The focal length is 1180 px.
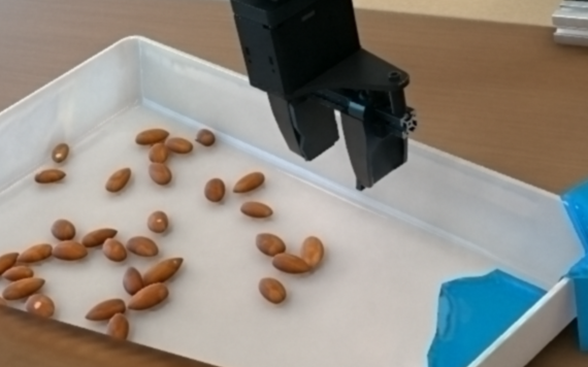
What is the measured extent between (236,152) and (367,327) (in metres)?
0.180

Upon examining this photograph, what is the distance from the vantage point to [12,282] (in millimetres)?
626

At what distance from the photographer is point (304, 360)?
0.545 m

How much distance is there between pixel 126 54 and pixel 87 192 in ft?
0.365

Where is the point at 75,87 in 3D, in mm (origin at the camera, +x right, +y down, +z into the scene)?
(-138, -61, 740)

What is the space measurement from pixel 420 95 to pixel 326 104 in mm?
176

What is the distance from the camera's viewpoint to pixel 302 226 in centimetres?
62.6

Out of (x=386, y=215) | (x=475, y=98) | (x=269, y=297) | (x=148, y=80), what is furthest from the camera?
(x=148, y=80)

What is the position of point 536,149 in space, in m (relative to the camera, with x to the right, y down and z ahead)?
(0.131, -0.018, 0.642)

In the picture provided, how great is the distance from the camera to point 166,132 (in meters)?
0.720

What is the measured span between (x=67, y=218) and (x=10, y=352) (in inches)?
10.65

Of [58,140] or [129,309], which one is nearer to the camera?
[129,309]

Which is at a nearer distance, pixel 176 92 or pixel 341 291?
pixel 341 291

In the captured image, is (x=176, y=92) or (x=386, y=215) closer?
(x=386, y=215)

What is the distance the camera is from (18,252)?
2.165ft

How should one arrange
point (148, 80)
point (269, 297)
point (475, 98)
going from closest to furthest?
point (269, 297), point (475, 98), point (148, 80)

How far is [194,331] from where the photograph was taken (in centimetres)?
57.6

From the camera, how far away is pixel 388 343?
1.780ft

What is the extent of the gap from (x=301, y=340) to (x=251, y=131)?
172mm

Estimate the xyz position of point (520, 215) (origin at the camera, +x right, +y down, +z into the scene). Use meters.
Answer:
(0.106, 0.015, 0.556)

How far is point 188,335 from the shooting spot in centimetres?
57.4

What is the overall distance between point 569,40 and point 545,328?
0.265 meters

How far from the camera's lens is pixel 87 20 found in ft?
2.920
